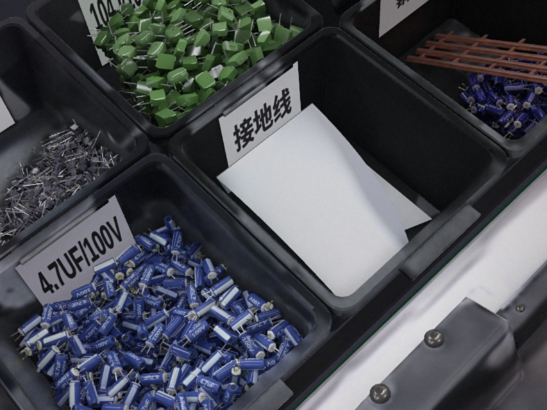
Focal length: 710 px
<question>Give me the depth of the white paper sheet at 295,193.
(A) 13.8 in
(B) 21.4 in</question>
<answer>A</answer>
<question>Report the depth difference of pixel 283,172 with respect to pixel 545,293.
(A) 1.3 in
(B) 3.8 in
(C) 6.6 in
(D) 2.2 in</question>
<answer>D</answer>
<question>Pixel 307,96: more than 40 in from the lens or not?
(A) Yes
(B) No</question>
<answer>B</answer>
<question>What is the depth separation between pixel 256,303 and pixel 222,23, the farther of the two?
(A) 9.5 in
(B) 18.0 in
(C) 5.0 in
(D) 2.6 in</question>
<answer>D</answer>
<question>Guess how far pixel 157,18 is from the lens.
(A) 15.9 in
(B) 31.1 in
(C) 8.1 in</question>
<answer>A</answer>
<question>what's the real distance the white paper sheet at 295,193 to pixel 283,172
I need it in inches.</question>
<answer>0.5 in</answer>
